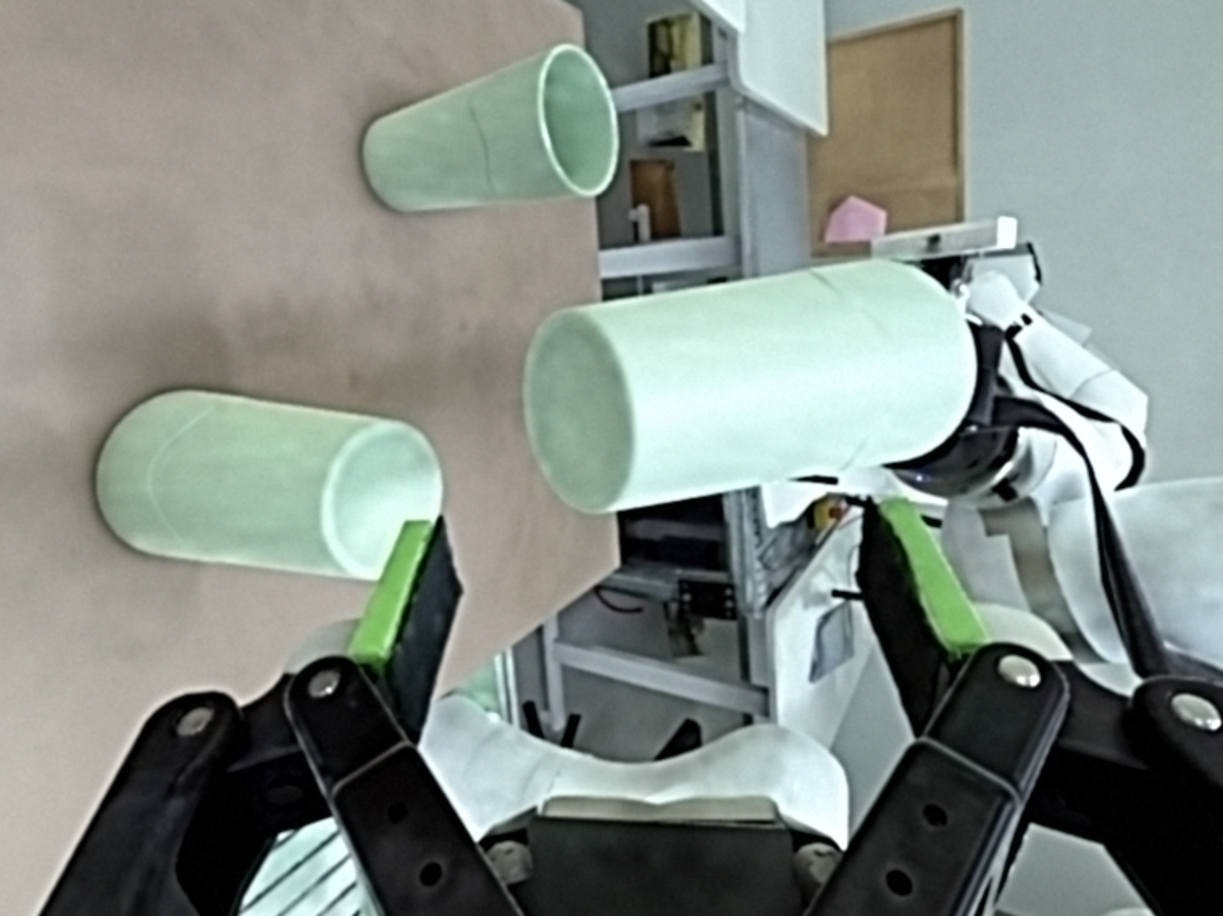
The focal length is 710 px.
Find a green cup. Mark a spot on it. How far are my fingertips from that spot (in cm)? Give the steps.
Where the fingertips would meet: at (649, 513), depth ~ 16.1 cm
Green cup: at (904, 350), depth ~ 25.7 cm
Forward = object depth - fingertip depth = 25.7 - 16.1 = 9.6 cm
Right of the fingertips ~ 10.4 cm
Down from the fingertips ~ -3.9 cm
Distance = sqrt(forward**2 + right**2 + down**2) = sqrt(9.6**2 + 10.4**2 + (-3.9)**2) = 14.7 cm
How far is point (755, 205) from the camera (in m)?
1.450
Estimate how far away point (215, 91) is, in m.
0.405
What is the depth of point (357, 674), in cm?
11.0
